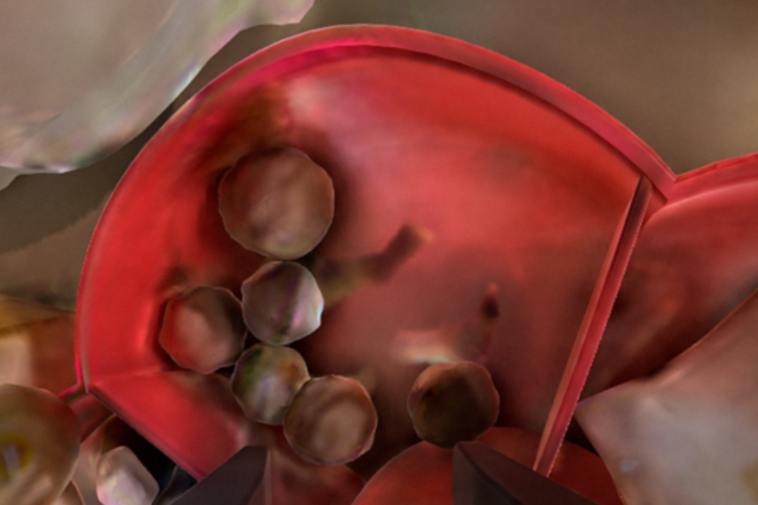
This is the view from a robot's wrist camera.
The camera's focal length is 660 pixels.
### the walnut near column 278, row 300, width
2.2 cm

### How far is the walnut near column 278, row 300 from where the picture was taken?
17.2 cm

